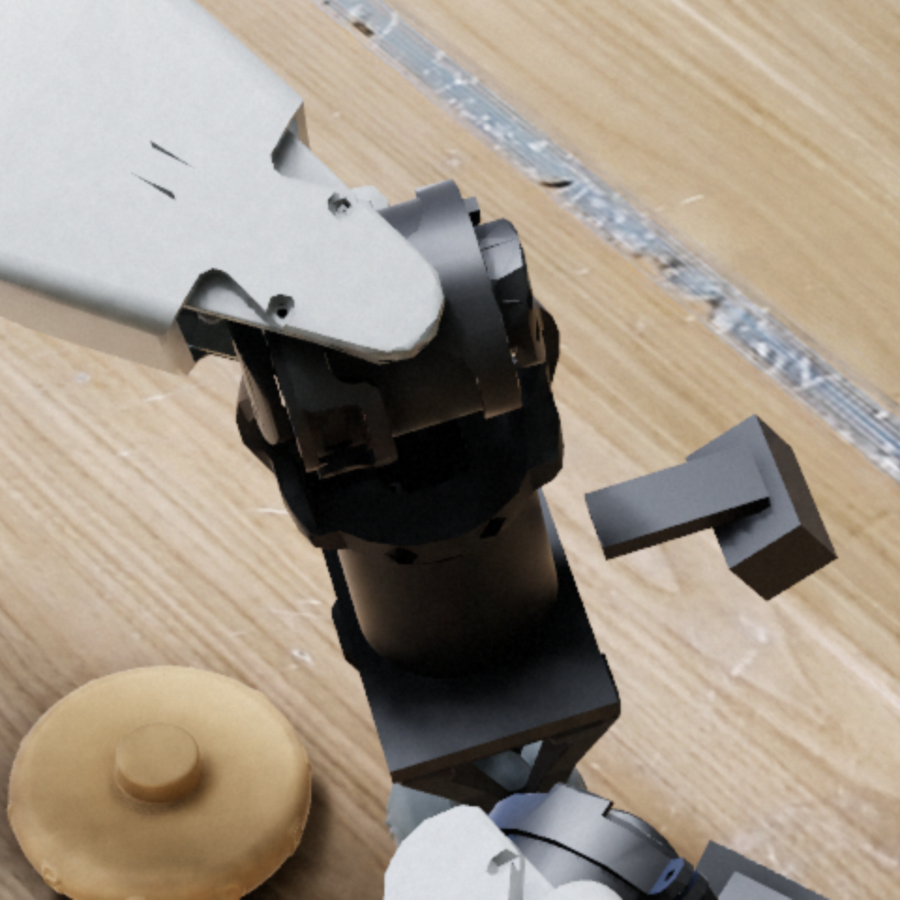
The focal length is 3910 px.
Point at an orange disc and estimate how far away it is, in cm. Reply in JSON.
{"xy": [141, 756], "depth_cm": 120.1}
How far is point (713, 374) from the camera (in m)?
1.358
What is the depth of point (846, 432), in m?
1.339
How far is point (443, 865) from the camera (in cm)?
85.9
